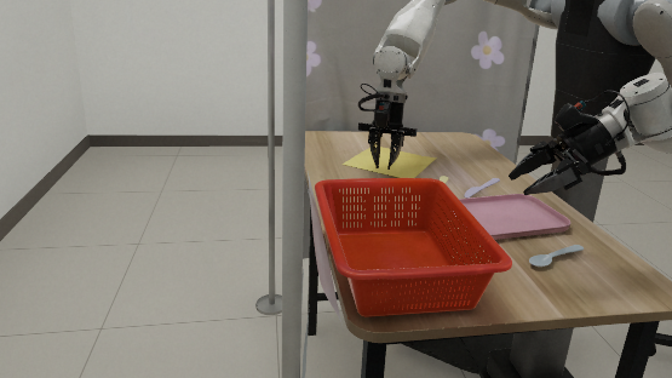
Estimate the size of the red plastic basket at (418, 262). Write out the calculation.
Physical span ≈ 25.8 cm
Edge pixels: (330, 249), (492, 238)
Span in the image = √((492 − 330)² + (249 − 238)²) = 162 px
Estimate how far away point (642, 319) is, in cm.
83.0
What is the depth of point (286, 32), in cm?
46.4
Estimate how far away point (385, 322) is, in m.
0.76
